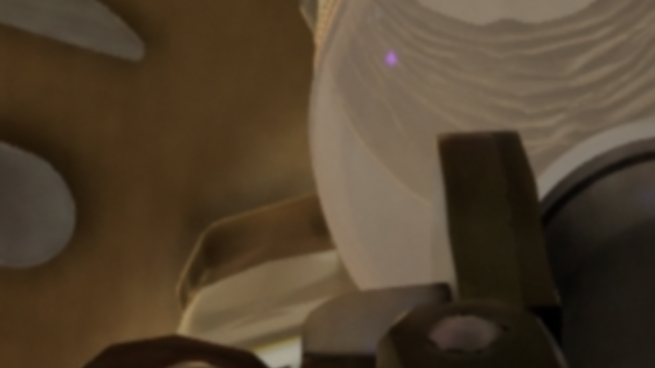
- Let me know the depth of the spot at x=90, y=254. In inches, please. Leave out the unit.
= 18.3
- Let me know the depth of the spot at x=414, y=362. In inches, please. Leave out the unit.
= 4.7
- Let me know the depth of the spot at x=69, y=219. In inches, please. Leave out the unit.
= 17.9
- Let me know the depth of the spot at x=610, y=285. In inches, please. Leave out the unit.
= 6.1
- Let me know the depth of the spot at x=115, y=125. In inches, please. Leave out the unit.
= 17.8
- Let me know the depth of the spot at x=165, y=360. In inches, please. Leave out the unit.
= 4.8
